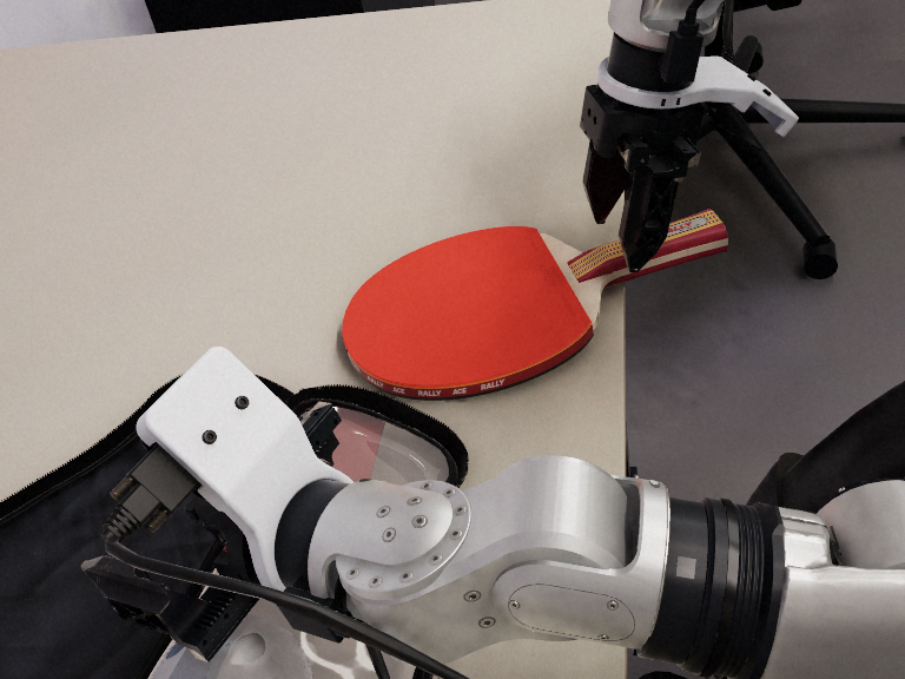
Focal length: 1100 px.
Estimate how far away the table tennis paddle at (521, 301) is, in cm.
70.8
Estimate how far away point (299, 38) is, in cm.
107.0
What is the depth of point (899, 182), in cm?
200.9
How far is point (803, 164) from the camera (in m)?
2.098
